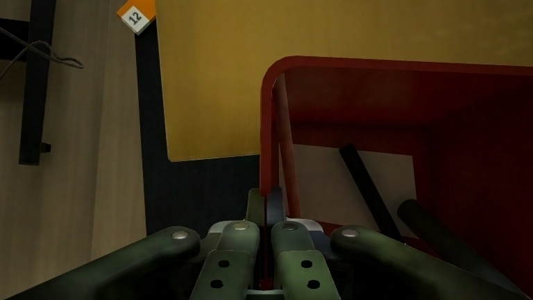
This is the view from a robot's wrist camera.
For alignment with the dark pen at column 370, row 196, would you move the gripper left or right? Right
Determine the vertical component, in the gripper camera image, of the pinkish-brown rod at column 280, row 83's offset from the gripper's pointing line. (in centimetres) Up: 5.2 centimetres
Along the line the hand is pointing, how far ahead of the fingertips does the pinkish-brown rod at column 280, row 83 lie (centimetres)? 0.8 centimetres
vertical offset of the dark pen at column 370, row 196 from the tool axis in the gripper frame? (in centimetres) Down: 2.3 centimetres
